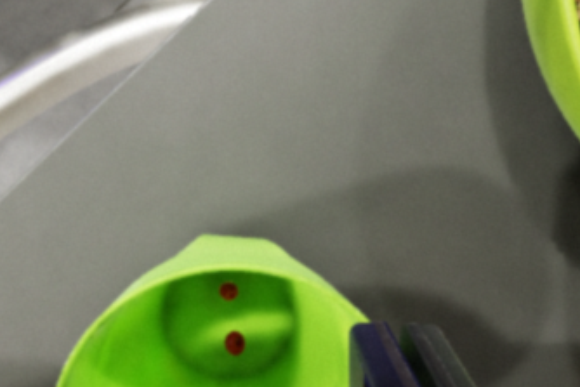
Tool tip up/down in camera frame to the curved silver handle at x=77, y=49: up
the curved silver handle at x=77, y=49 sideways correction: 9.5 centimetres to the left
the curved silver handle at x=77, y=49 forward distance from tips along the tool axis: 22.3 centimetres
